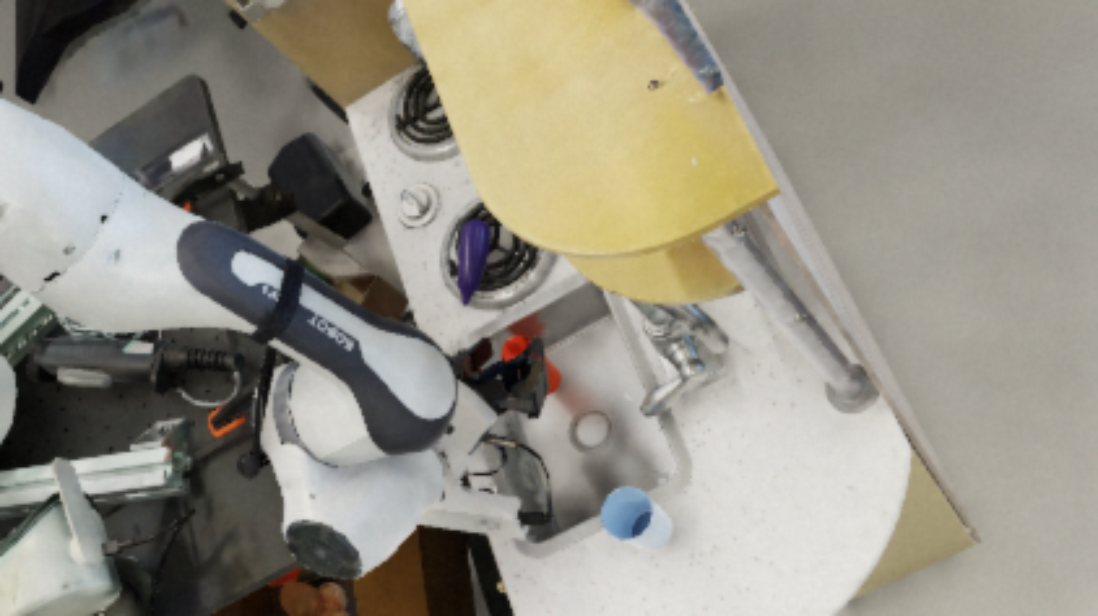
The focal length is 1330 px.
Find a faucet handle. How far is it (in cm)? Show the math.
Location: (688, 367)
Edge pixels: (643, 412), (699, 356)
Size in the image = √((699 − 643)² + (412 − 356)²) = 79 px
True size ≈ 7.4 cm
Depth = focal length × true size / size in the image = 1330 × 7.4 / 79 = 124.6 cm
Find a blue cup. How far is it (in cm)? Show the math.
Location: (636, 510)
Edge pixels: (609, 495), (661, 548)
Size in the image = √((661 − 609)² + (548 − 495)²) = 74 px
True size ≈ 6.9 cm
Depth = focal length × true size / size in the image = 1330 × 6.9 / 74 = 124.0 cm
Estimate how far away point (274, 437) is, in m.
1.06
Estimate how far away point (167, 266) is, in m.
0.92
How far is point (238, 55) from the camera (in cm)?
250.1
